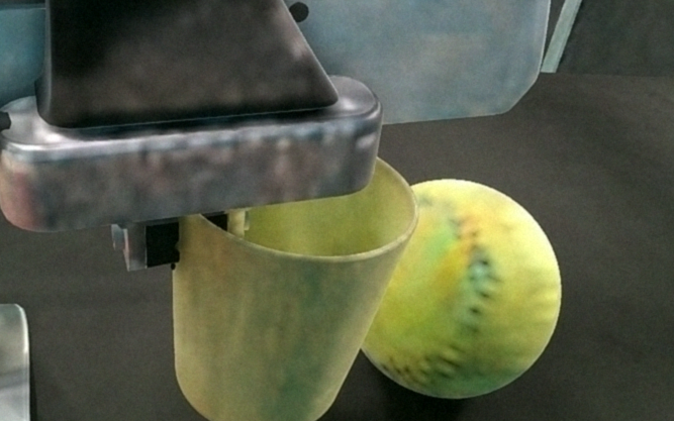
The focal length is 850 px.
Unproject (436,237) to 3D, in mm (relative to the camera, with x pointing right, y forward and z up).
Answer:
(38, 329, -11)

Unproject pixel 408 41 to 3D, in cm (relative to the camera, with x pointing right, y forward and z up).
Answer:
(1.9, 21.8, 4.4)

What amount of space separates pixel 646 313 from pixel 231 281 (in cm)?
30.8

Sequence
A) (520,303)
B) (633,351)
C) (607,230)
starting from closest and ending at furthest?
(520,303) → (633,351) → (607,230)

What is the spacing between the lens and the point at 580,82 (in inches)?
29.93

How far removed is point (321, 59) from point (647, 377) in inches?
11.30

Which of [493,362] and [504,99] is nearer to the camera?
[504,99]

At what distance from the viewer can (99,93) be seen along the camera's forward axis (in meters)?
0.175

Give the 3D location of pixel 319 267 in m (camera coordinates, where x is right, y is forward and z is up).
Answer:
(-0.005, 0.228, -0.015)

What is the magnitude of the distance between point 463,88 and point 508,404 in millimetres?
199

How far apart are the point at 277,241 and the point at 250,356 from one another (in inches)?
2.50

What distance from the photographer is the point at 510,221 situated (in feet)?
1.108

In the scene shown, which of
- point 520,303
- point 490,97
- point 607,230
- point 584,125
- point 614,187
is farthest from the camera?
point 584,125

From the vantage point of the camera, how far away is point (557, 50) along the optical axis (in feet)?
5.357

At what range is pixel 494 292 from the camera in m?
0.323

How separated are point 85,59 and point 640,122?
0.616m

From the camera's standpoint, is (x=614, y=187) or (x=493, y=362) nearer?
(x=493, y=362)

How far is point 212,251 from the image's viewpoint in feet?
0.764

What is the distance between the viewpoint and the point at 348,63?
21.6 centimetres

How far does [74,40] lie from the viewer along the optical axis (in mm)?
172

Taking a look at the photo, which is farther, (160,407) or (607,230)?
(607,230)

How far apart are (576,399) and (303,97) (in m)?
0.263

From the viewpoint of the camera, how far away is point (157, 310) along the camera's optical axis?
0.390 metres
